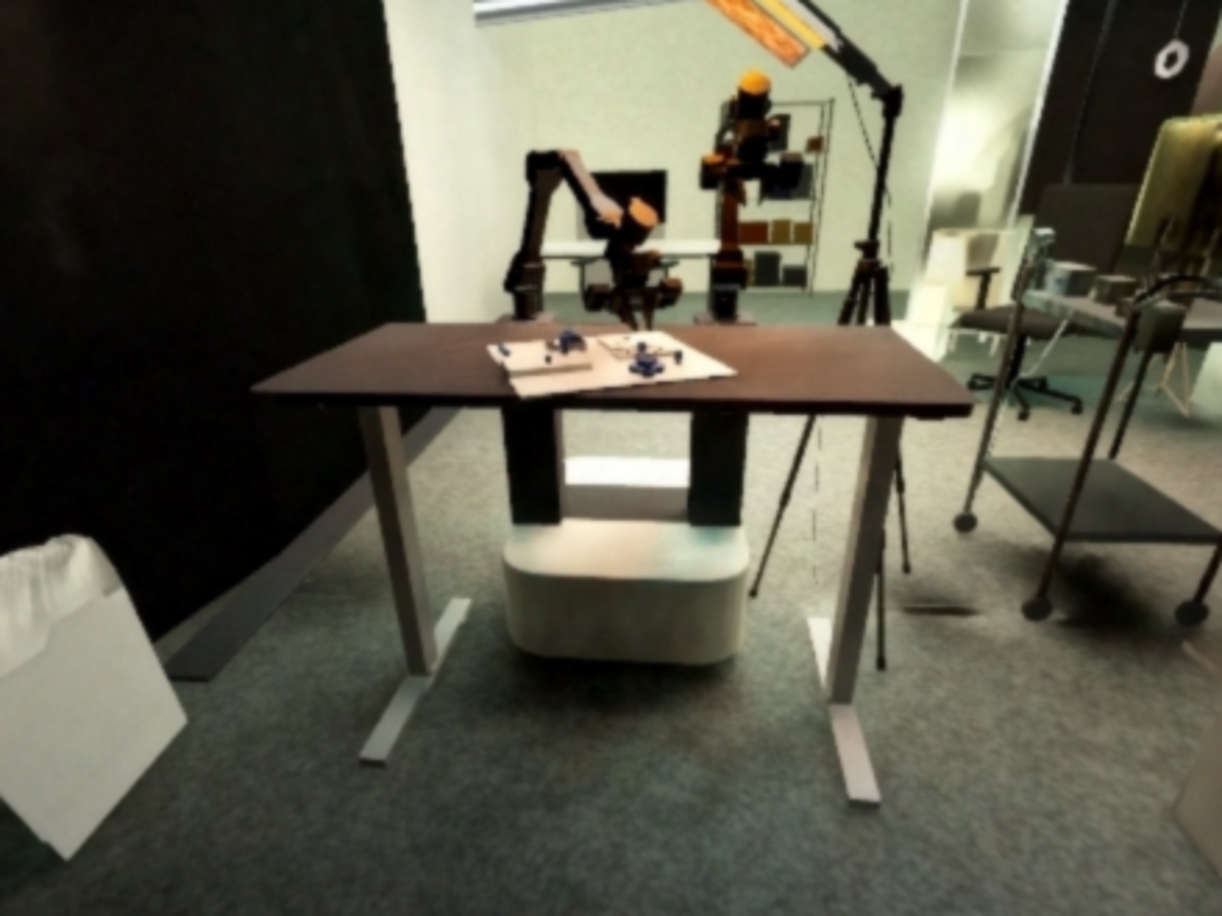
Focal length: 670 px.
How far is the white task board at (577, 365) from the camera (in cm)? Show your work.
Real size ≈ 38.1 cm
Edge pixels: (502, 373), (698, 353)
Apparent size = √((698 − 502)² + (373 − 353)²) = 197 px
Depth = focal length × real size ÷ apparent size = 670 × 38.1 ÷ 197 = 129.6 cm
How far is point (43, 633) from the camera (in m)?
1.319
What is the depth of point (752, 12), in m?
1.254
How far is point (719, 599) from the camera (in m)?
1.657
